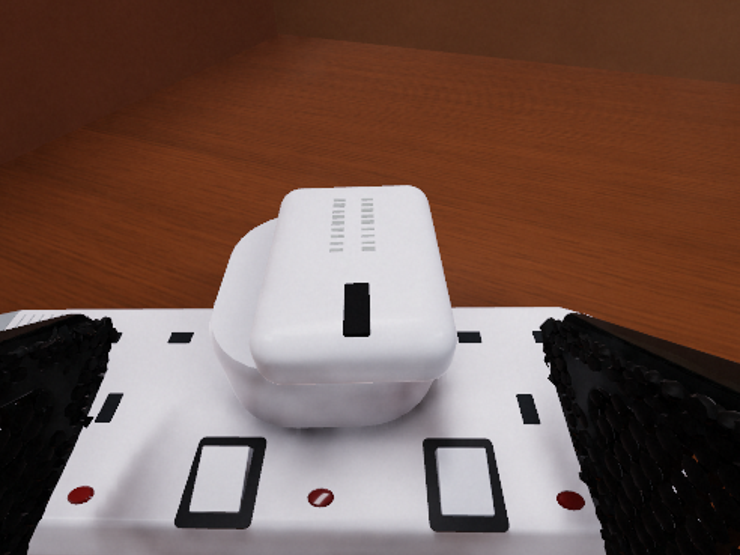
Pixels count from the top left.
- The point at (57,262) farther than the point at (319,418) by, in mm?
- 95 millimetres
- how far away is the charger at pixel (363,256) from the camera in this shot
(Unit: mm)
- 86 millimetres
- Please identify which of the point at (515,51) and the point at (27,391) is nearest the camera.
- the point at (27,391)
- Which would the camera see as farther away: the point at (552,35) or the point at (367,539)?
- the point at (552,35)
